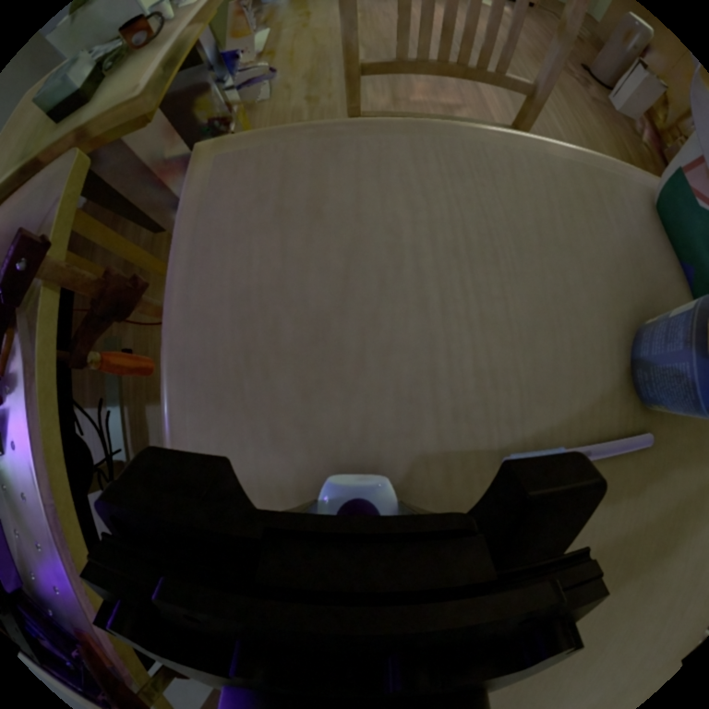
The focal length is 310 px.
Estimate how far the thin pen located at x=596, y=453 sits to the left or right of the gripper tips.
Lining my fingers up with the thin pen located at x=596, y=453 takes a sideways move of 159 mm right.
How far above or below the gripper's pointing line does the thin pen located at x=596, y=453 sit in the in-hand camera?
Measured in the wrist cam image, the thin pen located at x=596, y=453's vertical distance from the end effector's aim line is 9 mm up.
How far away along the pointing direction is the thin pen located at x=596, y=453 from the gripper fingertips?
Along the gripper's pointing direction, the thin pen located at x=596, y=453 lies ahead of the fingertips by 15 mm.
